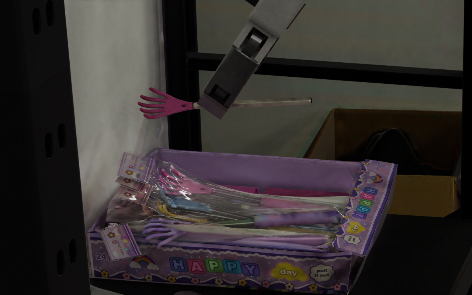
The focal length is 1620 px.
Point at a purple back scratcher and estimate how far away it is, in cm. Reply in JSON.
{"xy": [136, 241], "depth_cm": 176.2}
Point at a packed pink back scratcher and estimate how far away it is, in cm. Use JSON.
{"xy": [150, 171], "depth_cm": 181.4}
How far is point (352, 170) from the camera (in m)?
2.00
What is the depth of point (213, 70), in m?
2.02
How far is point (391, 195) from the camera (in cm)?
197.2
